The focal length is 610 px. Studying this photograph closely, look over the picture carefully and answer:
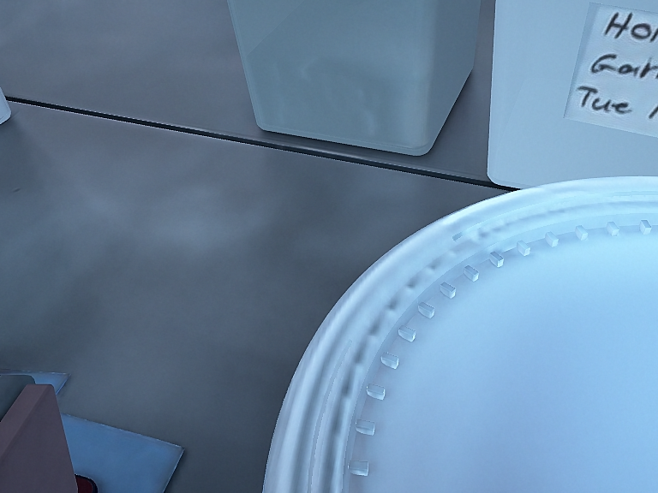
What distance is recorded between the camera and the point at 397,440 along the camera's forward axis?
0.591 ft

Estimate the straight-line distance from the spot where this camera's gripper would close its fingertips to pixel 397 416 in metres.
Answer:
0.098

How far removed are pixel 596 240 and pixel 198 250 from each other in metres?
0.408

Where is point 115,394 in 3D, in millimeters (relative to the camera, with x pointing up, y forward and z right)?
(-114, 473, -164)

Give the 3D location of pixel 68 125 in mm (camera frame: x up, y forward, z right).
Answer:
(152, 770, -326)

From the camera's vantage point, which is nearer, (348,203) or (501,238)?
(501,238)

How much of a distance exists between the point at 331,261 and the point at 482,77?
35.6 cm

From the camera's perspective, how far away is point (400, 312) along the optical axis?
0.210m

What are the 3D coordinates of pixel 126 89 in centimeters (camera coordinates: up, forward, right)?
(21.0, 82.2, -27.1)

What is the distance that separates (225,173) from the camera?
0.666 metres

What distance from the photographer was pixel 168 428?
44.7 cm

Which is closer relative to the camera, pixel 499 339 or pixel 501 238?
pixel 499 339

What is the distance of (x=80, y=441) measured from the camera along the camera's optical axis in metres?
0.443

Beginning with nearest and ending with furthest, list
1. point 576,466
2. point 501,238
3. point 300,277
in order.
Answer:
1. point 576,466
2. point 501,238
3. point 300,277

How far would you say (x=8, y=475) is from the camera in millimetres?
67

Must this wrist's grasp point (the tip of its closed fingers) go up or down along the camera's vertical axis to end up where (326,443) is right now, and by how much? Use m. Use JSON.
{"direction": "down", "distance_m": 0.036}

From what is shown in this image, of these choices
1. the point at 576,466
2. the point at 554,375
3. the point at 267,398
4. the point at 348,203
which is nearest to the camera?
the point at 576,466

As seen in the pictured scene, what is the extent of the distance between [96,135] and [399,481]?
68.0 cm

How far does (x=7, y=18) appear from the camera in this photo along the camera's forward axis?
3.418ft

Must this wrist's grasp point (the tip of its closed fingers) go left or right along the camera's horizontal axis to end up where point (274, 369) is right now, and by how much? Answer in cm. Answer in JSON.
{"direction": "left", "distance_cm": 4.8}

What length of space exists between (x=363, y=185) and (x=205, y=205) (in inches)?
6.44

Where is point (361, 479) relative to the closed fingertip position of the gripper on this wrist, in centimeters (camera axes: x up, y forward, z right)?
(-4.6, 7.6, 0.3)

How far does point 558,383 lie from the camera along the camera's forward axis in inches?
7.60

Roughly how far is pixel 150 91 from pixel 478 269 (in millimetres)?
683

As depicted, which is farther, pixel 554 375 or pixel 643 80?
pixel 643 80

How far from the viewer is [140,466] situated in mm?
424

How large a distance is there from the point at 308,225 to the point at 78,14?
2.280 ft
